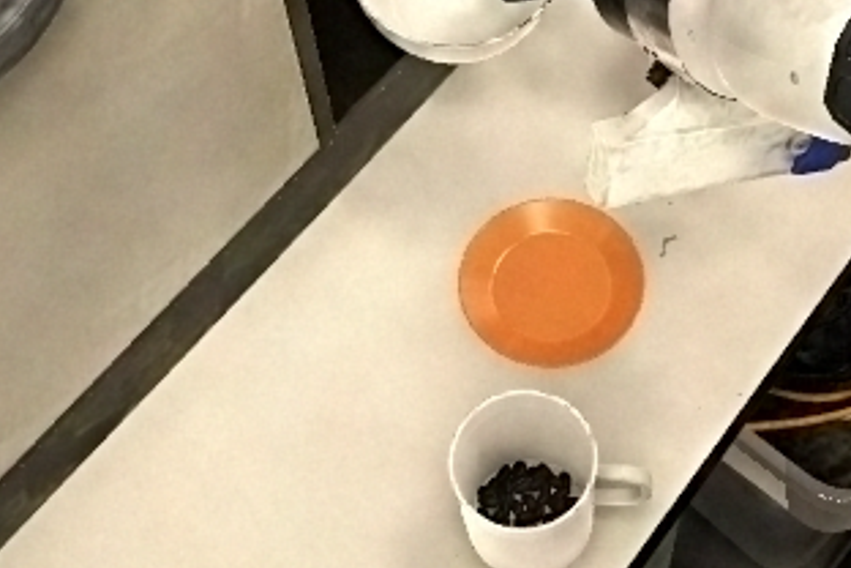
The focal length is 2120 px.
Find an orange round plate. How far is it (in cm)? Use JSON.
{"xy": [552, 315], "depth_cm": 115.3}
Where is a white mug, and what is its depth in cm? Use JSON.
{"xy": [533, 413], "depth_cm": 105.9}
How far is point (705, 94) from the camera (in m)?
1.01
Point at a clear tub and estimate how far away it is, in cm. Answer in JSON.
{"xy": [822, 506], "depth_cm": 134.5}
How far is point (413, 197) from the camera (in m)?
1.20
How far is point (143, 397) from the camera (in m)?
1.13
